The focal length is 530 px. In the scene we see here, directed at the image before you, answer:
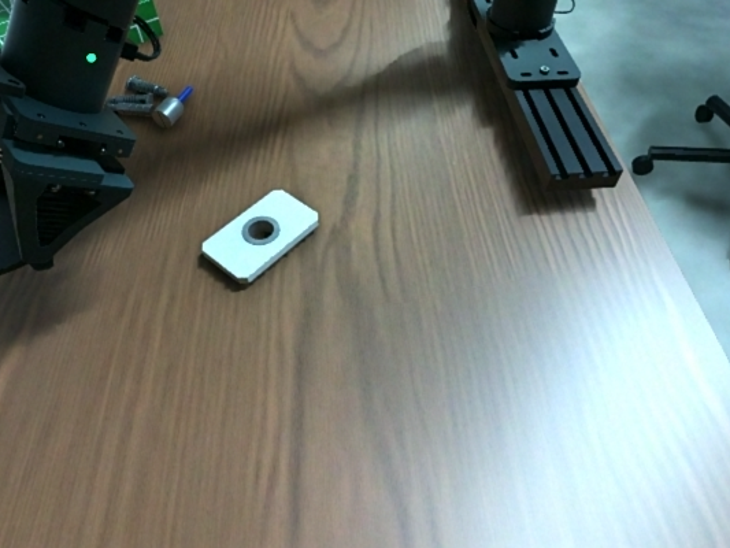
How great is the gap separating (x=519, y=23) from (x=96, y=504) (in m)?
0.531

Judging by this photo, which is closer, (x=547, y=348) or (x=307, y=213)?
(x=547, y=348)

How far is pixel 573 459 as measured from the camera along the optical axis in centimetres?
33.1

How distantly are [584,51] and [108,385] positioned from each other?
2.062 meters

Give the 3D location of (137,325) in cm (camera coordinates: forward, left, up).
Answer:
(38.8, 16.5, -3.7)

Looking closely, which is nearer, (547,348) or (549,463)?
(549,463)

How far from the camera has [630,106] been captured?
5.750 feet

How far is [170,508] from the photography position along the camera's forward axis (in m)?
0.314

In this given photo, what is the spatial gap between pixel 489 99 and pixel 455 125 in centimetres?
5.8

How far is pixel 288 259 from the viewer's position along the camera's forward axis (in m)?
0.425

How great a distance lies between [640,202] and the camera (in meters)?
0.463

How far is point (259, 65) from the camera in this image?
23.11 inches

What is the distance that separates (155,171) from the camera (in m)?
0.485

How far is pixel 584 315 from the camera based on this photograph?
15.50 inches

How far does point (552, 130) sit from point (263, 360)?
31.1 centimetres

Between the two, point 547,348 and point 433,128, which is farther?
point 433,128

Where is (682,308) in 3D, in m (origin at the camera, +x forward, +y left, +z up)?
(0.397, -0.237, -0.026)

